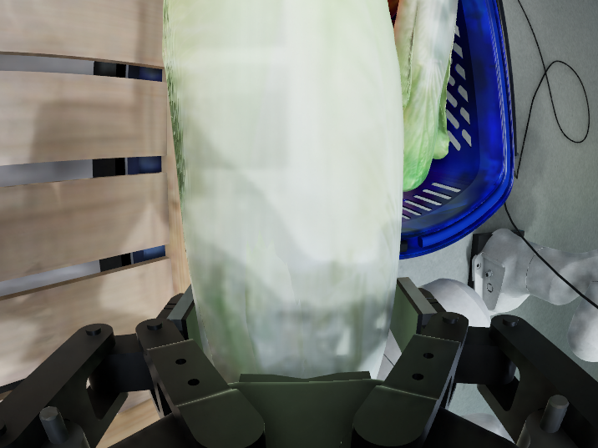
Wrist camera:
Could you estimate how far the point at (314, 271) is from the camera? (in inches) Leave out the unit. 4.0
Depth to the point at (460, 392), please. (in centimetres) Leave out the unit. 91.4
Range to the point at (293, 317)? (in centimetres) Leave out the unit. 10.2
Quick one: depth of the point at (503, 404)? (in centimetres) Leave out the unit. 8.8
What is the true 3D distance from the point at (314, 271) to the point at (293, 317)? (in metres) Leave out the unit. 0.014
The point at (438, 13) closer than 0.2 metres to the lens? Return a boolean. False
